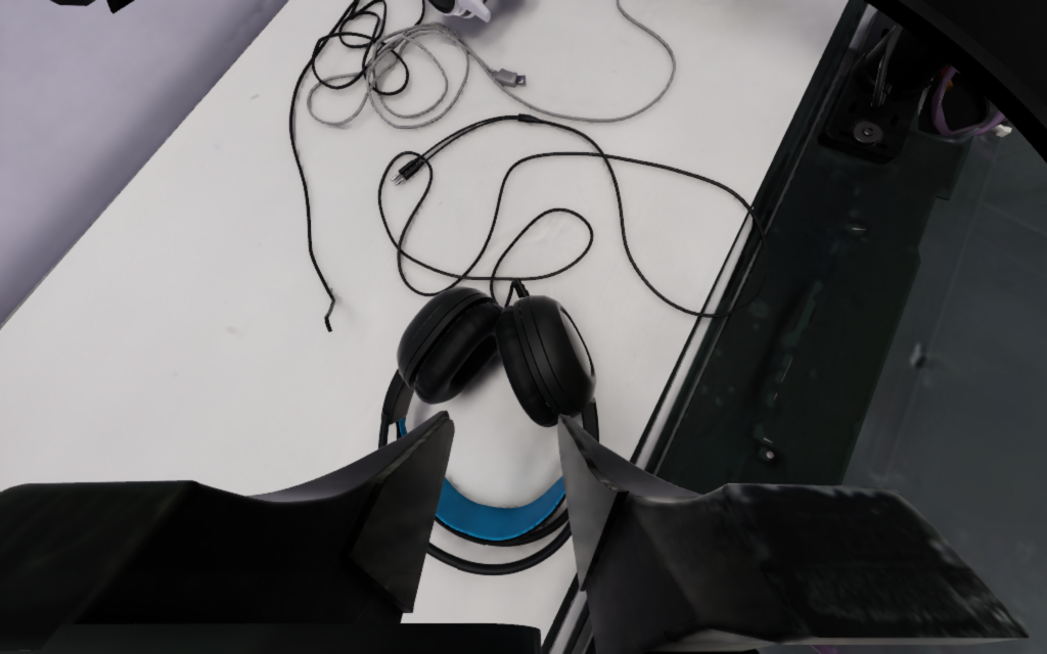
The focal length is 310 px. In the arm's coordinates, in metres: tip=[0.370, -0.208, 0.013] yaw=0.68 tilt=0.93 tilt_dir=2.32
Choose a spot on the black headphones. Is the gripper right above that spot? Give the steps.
Black headphones: pixel (439, 346)
Where the gripper would land: (522, 406)
Gap right in the picture ≈ -0.058 m
Gap up in the picture ≈ 0.042 m
Picture right, in the arm's axes = (cos(yaw), sin(yaw)) = (cos(0.68), sin(0.68)) = (0.778, 0.629)
Picture up, in the arm's axes = (-sin(yaw), cos(yaw)) = (-0.629, 0.778)
Move = gap right * picture right + gap up * picture up = -0.058 * (0.778, 0.629) + 0.042 * (-0.629, 0.778) = (-0.072, -0.004) m
Target = tip + move = (0.370, -0.208) + (-0.072, -0.004) = (0.298, -0.212) m
Length of the move = sqrt((-0.072)^2 + (-0.004)^2) = 0.072 m
Lined up (within 0.02 m)? 0.072 >= 0.02, so no
